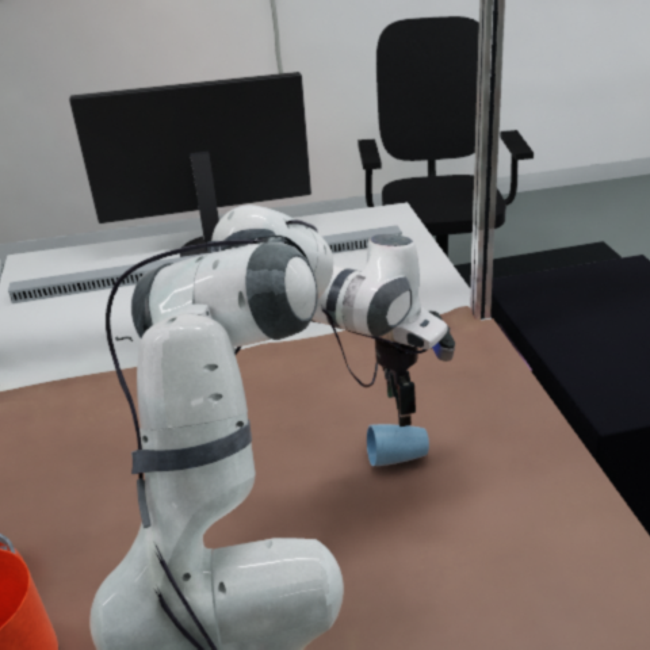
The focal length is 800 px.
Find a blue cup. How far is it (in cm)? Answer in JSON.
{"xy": [402, 443], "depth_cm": 149.8}
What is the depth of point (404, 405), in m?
1.382
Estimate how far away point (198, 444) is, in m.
0.783
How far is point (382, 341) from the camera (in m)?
1.366
